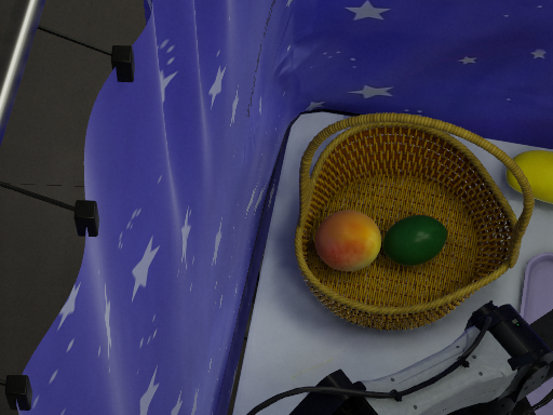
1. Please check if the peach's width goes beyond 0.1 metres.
No.
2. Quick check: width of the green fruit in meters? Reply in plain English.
To fit around the green fruit, the fingers should spread 0.07 metres.
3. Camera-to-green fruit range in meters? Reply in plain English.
The camera depth at the green fruit is 2.48 metres.
